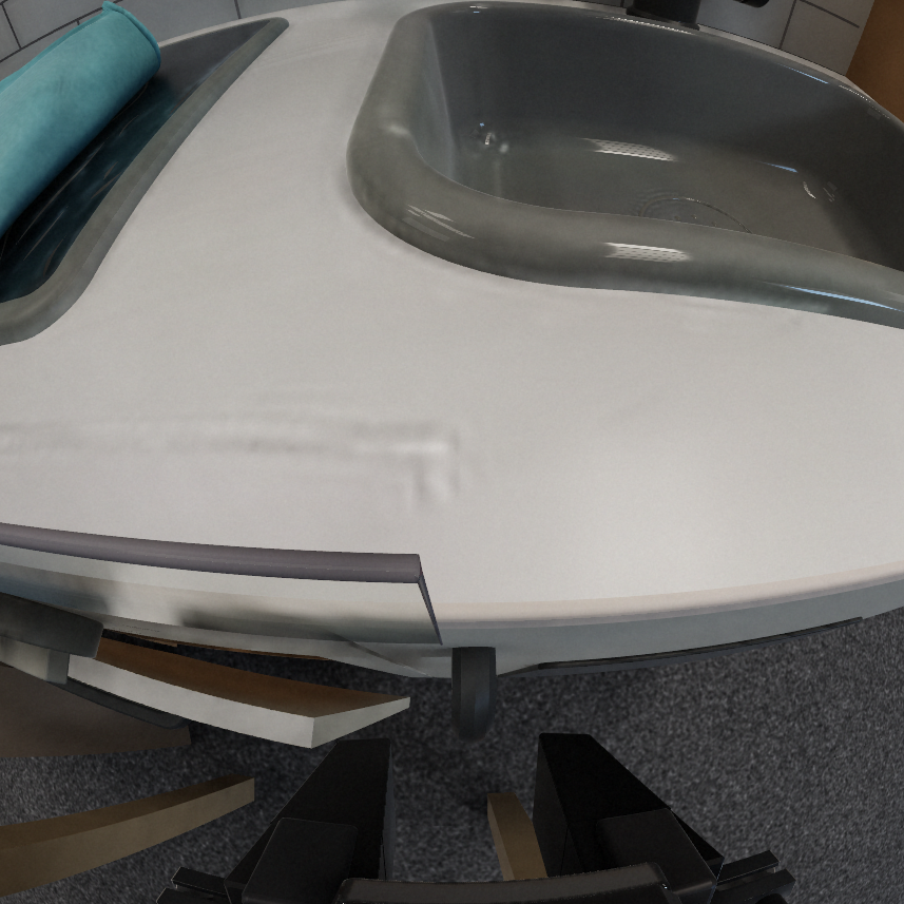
Along the tool's pointing axis, how far past the tip is the oven door @ column 218, row 704 (centimetres)? -> 4.2 cm
Along the tool's pointing axis, how far past the tip is pixel column 526, row 850 (centimetres)? -> 19.1 cm
Along the tool's pointing axis, how far past the tip is pixel column 80, row 685 (centimetres)? -> 11.0 cm
How far laterally do the gripper fingers have to travel to be aligned with the oven door @ column 218, row 704 (centimetres)? -> left 7.6 cm
Looking through the wrist camera, do I go up or down to face pixel column 526, row 850 head-on? -> down
Lateral offset, tool tip to pixel column 526, row 850 (centimetres)? -> right 5.0 cm
